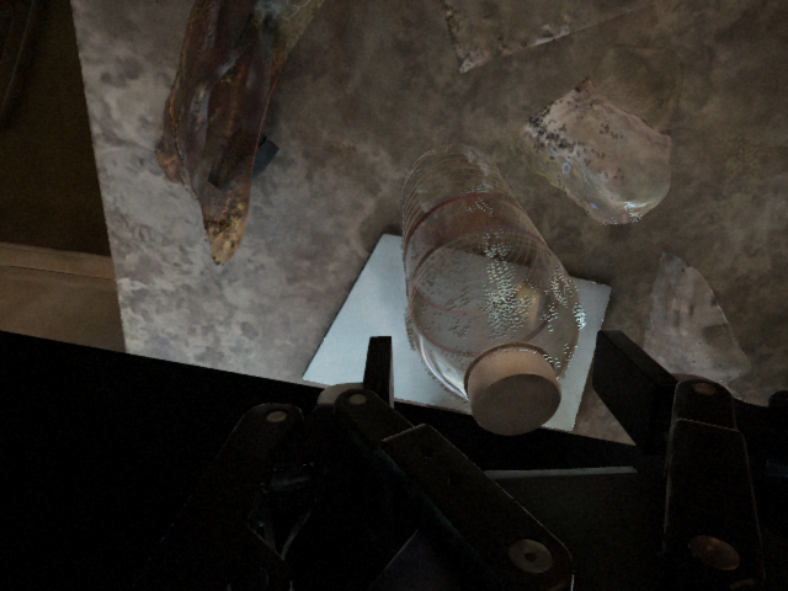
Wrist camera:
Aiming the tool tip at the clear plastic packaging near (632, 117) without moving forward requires 8.9cm to the right and 7.8cm up.
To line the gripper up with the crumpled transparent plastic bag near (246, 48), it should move 10.6cm to the left and 11.0cm up.
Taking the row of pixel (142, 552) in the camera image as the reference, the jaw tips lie above it.
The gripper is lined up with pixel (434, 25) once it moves 1.1cm to the left and 12.6cm up.
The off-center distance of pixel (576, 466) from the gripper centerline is 6.6cm to the right.
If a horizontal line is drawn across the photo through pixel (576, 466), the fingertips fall above it.
